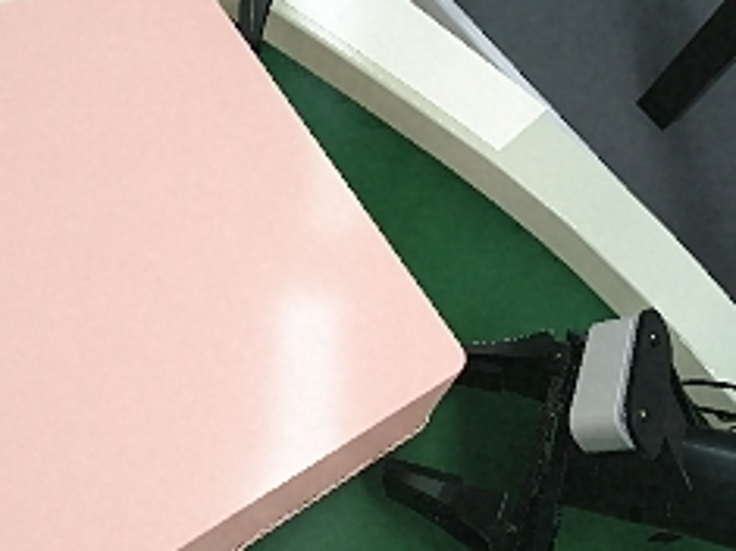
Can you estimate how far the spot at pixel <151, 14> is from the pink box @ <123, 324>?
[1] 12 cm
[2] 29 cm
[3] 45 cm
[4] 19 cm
4
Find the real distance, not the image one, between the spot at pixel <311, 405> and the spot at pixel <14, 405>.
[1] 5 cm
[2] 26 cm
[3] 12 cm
3
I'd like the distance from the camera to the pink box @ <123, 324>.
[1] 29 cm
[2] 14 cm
1
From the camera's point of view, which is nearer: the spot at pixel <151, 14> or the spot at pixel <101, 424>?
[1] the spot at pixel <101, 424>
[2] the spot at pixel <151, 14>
1
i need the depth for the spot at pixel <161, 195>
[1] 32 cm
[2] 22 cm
1
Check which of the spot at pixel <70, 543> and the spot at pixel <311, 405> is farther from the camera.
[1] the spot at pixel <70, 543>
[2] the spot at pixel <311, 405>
2
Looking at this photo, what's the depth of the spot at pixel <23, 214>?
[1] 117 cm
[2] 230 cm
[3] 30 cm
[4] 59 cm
3
